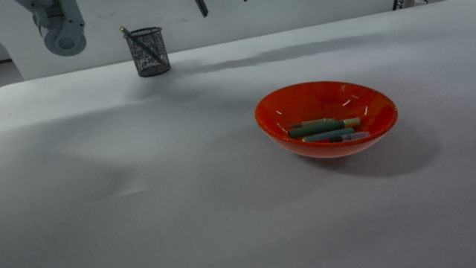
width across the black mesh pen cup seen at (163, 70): 3.2 inches.
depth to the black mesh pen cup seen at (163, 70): 26.9 inches.
